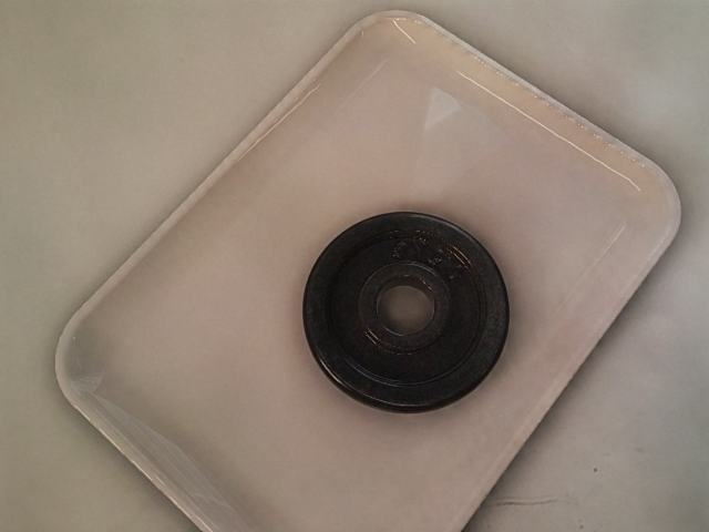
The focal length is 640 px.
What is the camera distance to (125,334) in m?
0.304

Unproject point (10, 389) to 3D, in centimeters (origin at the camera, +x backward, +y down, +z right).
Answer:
(-30.3, 5.9, -16.4)

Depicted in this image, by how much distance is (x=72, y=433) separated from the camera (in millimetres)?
295

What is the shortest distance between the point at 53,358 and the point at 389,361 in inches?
6.38

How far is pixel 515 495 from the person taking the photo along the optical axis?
278 millimetres

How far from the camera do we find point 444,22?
14.02 inches

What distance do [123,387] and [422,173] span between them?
17.8 cm

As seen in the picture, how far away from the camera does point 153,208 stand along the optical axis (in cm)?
32.9

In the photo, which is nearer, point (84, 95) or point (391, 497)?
point (391, 497)

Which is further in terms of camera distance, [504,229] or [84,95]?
[84,95]

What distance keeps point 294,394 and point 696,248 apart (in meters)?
0.205

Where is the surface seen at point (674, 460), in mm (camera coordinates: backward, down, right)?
(-279, 85, 140)

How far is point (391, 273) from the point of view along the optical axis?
11.48 inches

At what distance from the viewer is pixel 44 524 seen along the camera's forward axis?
11.14 inches

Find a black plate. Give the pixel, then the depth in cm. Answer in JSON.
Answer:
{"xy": [406, 244], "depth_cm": 30.0}

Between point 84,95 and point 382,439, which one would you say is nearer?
point 382,439

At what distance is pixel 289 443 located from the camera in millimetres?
285

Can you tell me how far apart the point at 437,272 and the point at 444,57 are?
0.402ft
